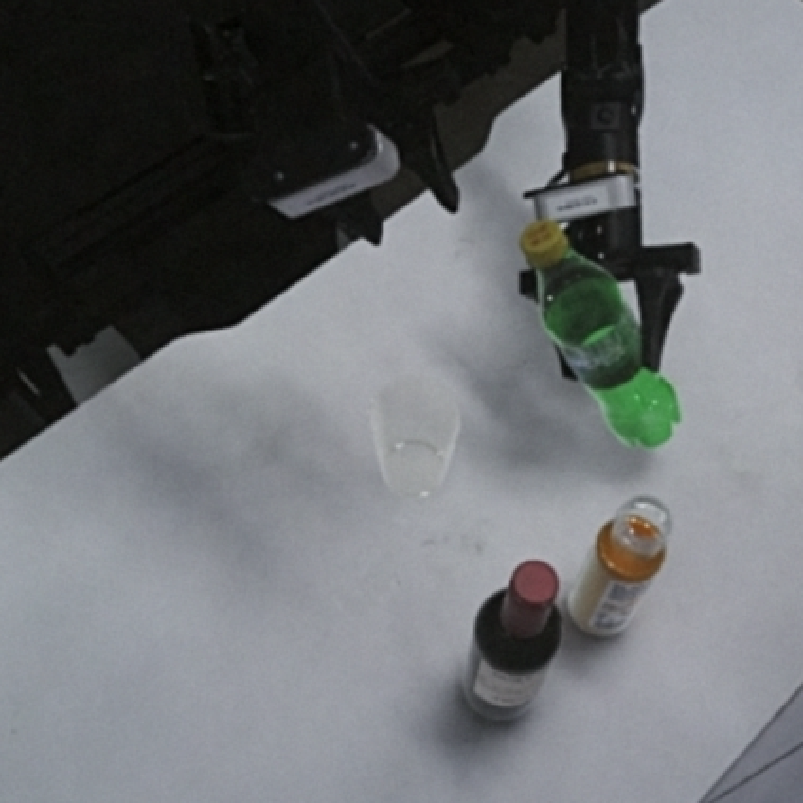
[request] Is the transparent cup at (425, 444) small enough across to fit a 10 centimeters opening?
[reply] yes
[request] The orange juice bottle at (605, 599) to the green soda bottle at (622, 389), how far? Tell me briefly.
[reply] My estimate is 16.3 centimeters.
